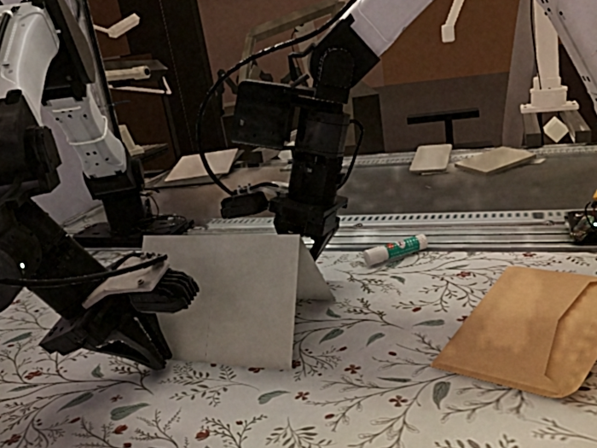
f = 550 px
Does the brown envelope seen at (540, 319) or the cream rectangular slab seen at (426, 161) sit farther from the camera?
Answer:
The cream rectangular slab.
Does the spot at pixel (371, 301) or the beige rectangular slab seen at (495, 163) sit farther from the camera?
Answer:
The beige rectangular slab seen at (495, 163).
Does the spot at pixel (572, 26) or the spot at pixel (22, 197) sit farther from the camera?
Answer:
The spot at pixel (572, 26).
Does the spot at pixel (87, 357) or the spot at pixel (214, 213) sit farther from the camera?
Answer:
The spot at pixel (214, 213).
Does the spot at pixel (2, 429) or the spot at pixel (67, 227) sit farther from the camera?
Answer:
The spot at pixel (67, 227).
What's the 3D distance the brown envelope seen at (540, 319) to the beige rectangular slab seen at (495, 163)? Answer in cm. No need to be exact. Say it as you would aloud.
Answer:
Fifty-seven centimetres.
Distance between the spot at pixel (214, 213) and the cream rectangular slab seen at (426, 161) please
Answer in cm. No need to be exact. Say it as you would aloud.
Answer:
Forty-four centimetres.
